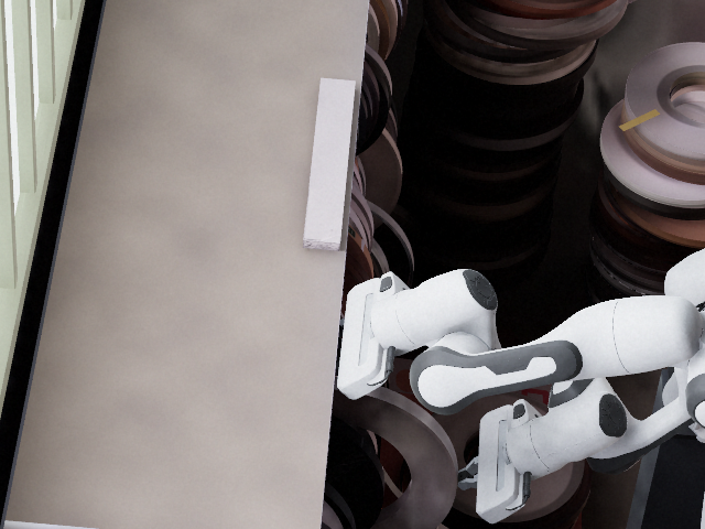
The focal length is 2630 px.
Tell me: the grey roll near 378,212 or the white board near 328,227, which is nearer the camera?
Answer:
the white board
Range to pixel 375,391? (in feet) No need to be exact. Write numbers in words.
Answer:
thirteen feet
please estimate depth for pixel 381,116
(in feet) No need to be exact. Write numbers in words.
Answer:
sixteen feet
Give me the depth of pixel 465,441. (in feet) No need to be exact. Write numbers in words.
Answer:
eighteen feet
farther from camera: pixel 692,250 or pixel 510,427?
Answer:
pixel 692,250
camera to pixel 510,74 distance pls
(in feet) No need to be exact. Write numbers in words.
Answer:
eighteen feet
From this vantage point, how far off is pixel 621,222? (in feet) No need to be exact. Write numbers in words.
Answer:
nineteen feet
